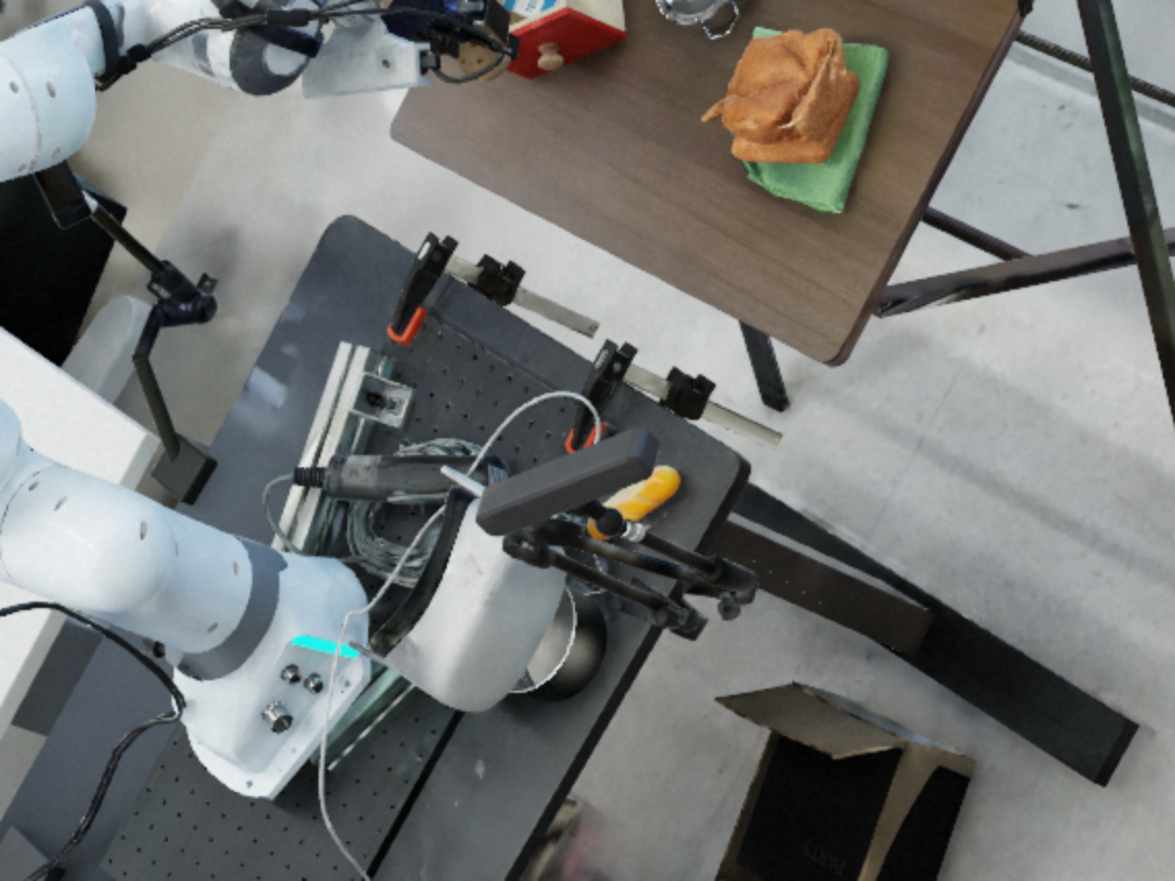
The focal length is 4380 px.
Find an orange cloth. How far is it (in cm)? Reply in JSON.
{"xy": [807, 100], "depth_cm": 375.1}
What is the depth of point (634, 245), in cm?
393.4
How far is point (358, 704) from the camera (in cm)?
388.3
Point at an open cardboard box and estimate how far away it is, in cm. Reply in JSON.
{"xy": [851, 811], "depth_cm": 428.4}
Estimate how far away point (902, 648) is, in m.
4.37
